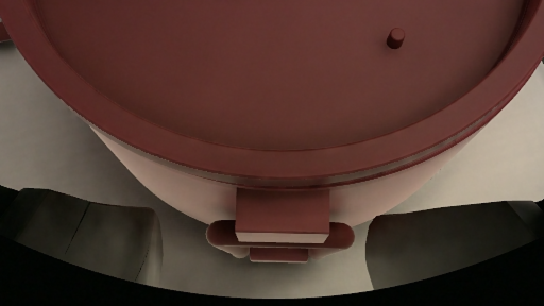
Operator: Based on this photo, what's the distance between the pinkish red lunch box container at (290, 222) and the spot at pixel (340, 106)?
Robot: roughly 32 millimeters
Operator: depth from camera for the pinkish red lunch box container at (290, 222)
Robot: roughly 115 millimeters
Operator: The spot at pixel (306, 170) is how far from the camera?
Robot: roughly 109 millimeters
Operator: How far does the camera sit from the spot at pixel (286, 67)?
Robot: roughly 131 millimeters
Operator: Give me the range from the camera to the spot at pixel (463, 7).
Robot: roughly 136 millimeters
